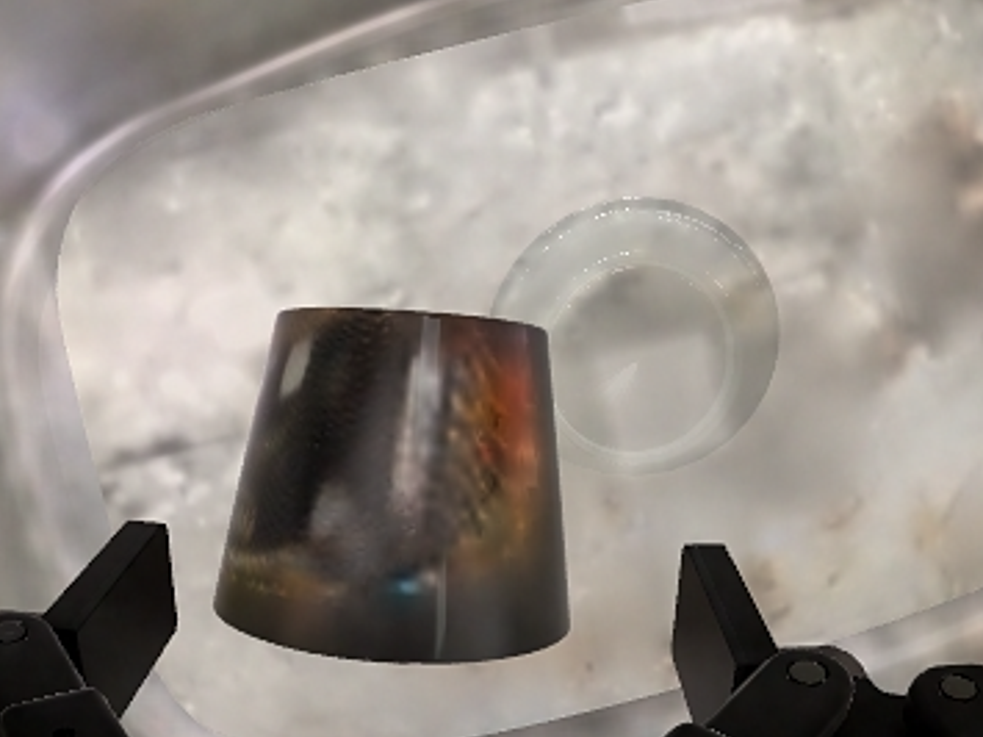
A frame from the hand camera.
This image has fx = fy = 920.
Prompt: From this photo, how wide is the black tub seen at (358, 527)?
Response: About 8.0 cm.

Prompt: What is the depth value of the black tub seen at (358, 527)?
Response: Around 19.8 cm.

